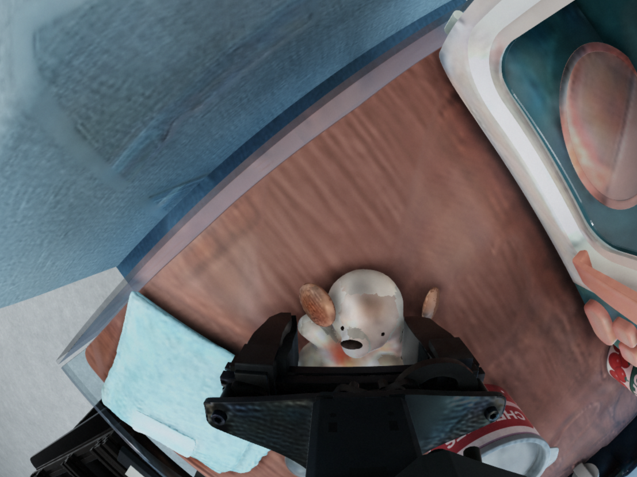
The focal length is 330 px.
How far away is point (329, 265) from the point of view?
166 mm

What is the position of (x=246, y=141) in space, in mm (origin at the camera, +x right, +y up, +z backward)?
(-87, 117, -379)

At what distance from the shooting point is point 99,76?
129 mm

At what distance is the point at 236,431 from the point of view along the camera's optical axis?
3.83 inches

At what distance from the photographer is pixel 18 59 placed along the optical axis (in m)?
0.088

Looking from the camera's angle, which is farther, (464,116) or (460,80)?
(464,116)

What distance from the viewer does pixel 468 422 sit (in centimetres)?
9.2

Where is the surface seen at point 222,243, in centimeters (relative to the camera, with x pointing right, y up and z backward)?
(-5.0, -0.3, -16.6)

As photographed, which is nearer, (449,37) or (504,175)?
(449,37)

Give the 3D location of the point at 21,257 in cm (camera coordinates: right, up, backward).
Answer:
(-24.2, -1.7, -19.1)

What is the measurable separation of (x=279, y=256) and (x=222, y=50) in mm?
138

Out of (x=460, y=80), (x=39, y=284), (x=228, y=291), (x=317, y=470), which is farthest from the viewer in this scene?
(x=39, y=284)

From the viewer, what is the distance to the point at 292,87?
0.320 metres

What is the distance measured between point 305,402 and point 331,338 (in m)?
0.057

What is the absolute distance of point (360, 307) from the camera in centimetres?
13.8

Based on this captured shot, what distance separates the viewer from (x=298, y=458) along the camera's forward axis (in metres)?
0.098

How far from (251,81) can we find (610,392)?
404 millimetres

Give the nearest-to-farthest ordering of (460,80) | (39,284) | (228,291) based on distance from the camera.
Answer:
(460,80) → (228,291) → (39,284)

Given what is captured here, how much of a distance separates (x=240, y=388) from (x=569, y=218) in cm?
16.3

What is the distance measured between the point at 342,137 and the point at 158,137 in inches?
6.03

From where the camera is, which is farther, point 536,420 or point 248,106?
point 248,106

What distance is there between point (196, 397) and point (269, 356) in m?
0.099

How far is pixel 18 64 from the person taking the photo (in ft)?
0.292
